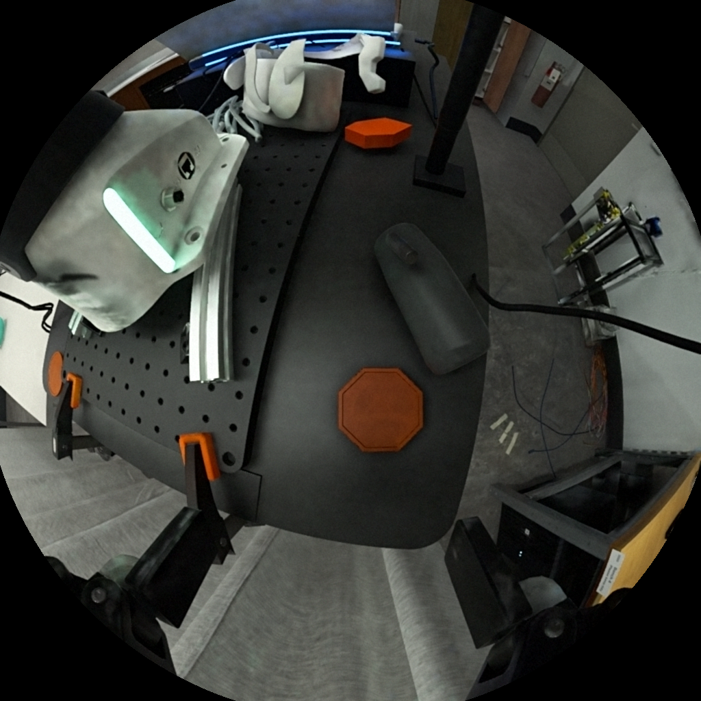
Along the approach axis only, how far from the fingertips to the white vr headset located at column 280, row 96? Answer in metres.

0.126 m

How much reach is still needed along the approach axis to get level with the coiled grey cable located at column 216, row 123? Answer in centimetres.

18.0 cm

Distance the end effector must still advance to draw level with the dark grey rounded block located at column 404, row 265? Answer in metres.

0.107 m

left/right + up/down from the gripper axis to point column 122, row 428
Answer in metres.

left 0.229 m / down 0.035 m

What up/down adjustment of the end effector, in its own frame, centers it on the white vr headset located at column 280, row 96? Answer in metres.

up 0.302 m

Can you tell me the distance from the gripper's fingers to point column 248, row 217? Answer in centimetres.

24.4 cm

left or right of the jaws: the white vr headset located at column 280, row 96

left

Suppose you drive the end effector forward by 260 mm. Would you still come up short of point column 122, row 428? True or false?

false

